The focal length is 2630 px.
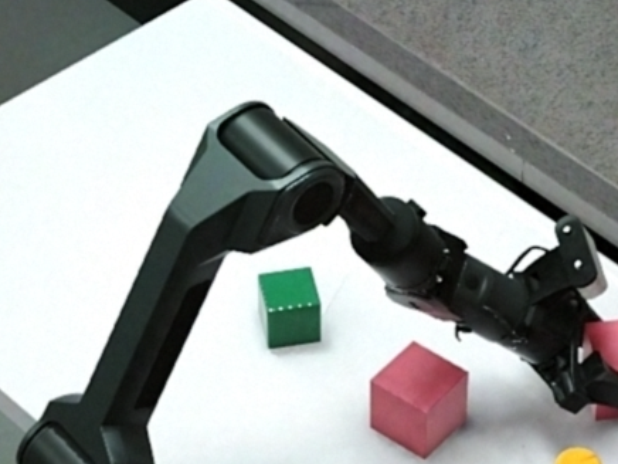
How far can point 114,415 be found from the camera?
1960 millimetres

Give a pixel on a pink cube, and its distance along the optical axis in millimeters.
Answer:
[416, 378], 2201 millimeters

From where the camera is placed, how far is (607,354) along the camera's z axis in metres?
2.219

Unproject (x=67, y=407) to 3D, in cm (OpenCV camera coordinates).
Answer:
(-18.1, 13.2, 198.8)

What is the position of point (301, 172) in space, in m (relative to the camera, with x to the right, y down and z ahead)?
(-0.006, -0.043, 1.887)

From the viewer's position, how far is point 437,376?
2202 mm

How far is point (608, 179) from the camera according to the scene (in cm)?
232.4

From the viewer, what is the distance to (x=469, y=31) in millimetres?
2477

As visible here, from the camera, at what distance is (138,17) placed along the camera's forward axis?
2.845 meters

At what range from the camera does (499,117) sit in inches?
94.42

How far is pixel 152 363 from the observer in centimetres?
194.7
